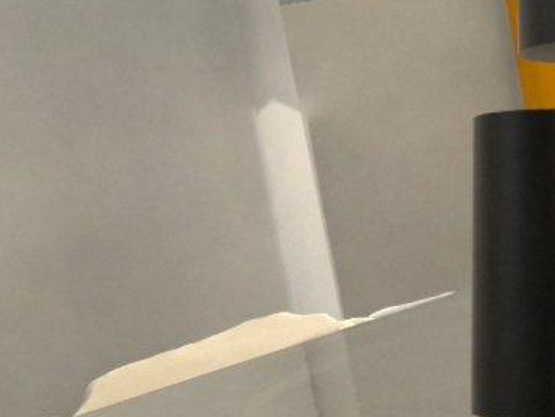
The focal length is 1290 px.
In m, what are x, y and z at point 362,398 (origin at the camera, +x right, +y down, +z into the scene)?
(0.028, 0.062, 0.419)

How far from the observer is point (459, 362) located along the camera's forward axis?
1.440 feet

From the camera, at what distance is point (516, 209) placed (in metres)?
0.106

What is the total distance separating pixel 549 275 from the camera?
0.104 metres

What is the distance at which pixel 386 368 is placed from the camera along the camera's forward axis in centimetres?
45.1

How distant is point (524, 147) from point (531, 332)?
0.60 inches

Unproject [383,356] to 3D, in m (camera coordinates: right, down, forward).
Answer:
(0.039, 0.054, 0.469)

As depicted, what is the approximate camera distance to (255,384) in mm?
466

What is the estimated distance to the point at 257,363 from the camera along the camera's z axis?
1.633 feet

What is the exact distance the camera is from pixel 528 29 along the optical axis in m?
0.106

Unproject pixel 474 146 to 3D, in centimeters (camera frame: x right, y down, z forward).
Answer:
(1.7, -0.5, 11.1)

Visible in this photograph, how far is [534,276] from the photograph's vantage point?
105mm

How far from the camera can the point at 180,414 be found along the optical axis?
446mm
